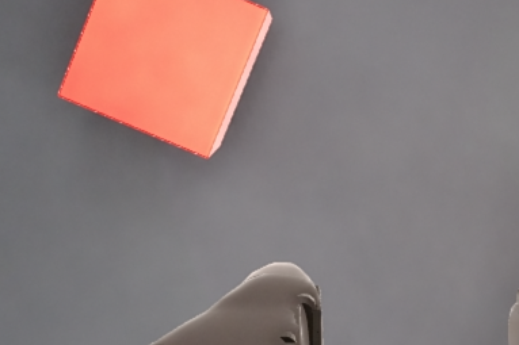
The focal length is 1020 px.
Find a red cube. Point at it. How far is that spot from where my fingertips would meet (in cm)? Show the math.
Where the fingertips would meet: at (388, 317), depth ≈ 10.9 cm
Red cube: at (184, 49), depth ≈ 18.5 cm
Ahead = object depth - fingertip depth = 18.5 - 10.9 = 7.6 cm
Right of the fingertips ≈ -3.3 cm
Down from the fingertips ≈ -4.3 cm
Distance = sqrt(ahead^2 + right^2 + down^2) = sqrt(7.6^2 + (-3.3)^2 + (-4.3)^2) = 9.3 cm
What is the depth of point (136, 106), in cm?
18.6
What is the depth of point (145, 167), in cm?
21.7
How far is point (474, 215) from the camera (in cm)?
22.2
